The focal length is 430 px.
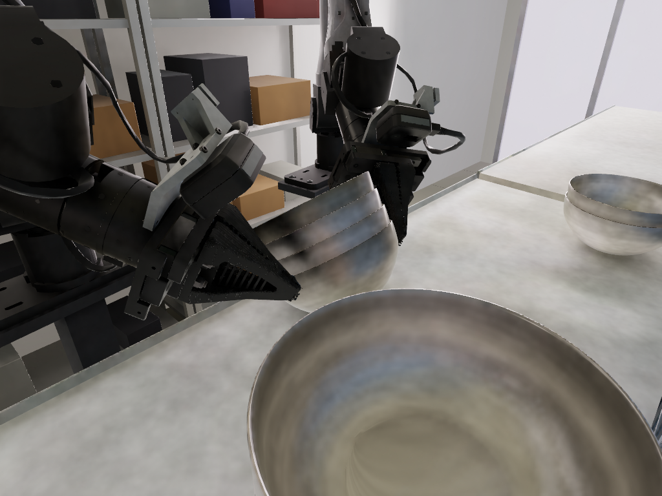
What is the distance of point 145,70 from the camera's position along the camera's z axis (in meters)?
1.40

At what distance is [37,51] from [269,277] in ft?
0.59

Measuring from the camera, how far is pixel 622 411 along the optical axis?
0.15 meters

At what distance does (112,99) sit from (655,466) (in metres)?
0.44

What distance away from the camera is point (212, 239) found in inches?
10.52

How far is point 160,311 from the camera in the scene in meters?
2.09

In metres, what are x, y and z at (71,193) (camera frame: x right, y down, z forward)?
(-0.142, -0.030, 0.235)

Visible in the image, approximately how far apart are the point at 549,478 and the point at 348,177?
342 millimetres

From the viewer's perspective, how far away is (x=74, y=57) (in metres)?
0.21

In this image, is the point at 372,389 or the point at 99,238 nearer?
the point at 372,389

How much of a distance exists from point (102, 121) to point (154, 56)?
0.905ft

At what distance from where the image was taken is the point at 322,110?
2.181ft

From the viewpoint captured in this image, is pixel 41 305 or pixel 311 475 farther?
pixel 41 305

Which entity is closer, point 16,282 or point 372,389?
point 372,389

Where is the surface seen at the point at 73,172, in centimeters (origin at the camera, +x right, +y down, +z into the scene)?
(-15.6, -4.5, 25.8)

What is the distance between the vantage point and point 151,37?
1385 mm

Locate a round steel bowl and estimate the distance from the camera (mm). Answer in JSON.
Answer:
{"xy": [595, 196], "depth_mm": 557}

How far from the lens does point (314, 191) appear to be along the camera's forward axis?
0.68 metres
